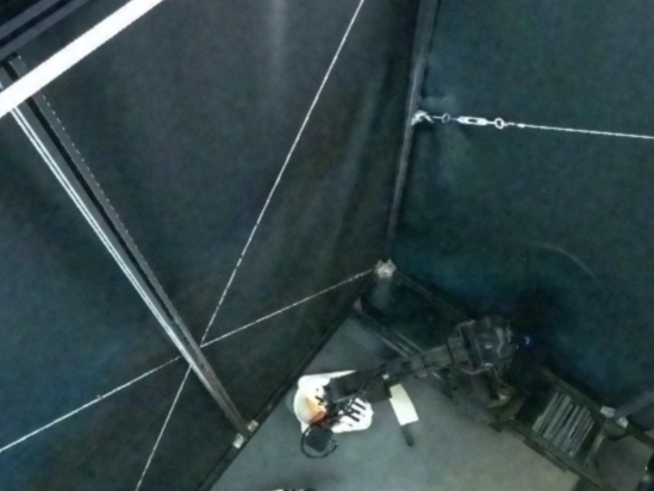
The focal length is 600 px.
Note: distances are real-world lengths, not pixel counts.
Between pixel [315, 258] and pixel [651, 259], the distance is 645 millimeters.
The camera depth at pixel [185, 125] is 660 millimeters.
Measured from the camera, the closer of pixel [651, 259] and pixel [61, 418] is pixel [61, 418].
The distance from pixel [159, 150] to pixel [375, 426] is 1096 millimeters.
